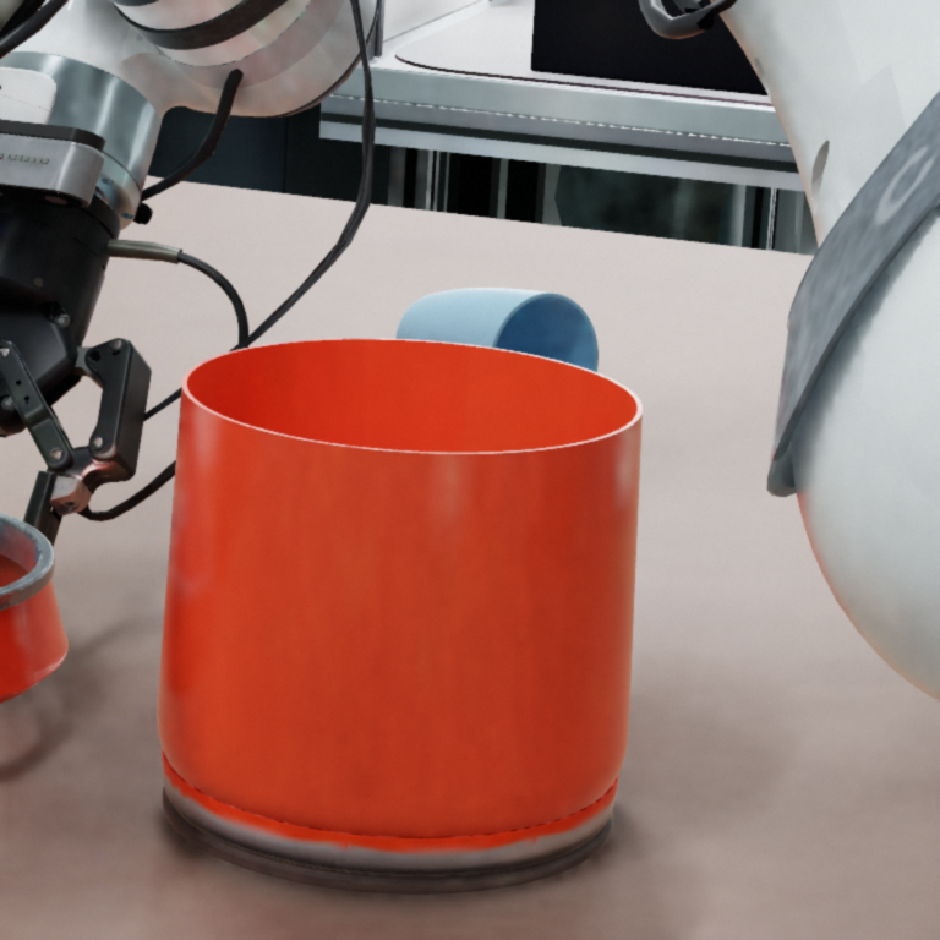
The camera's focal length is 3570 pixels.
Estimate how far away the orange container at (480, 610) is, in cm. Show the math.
True size ≈ 17.8 cm
Opposite edges: (165, 604), (632, 628)
Size in the image = √((632 - 165)² + (628 - 604)²) = 468 px
Distance = focal length × true size / size in the image = 3570 × 17.8 / 468 = 135.8 cm
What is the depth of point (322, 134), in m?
3.275
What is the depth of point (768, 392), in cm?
213.0
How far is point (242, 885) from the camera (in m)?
1.334
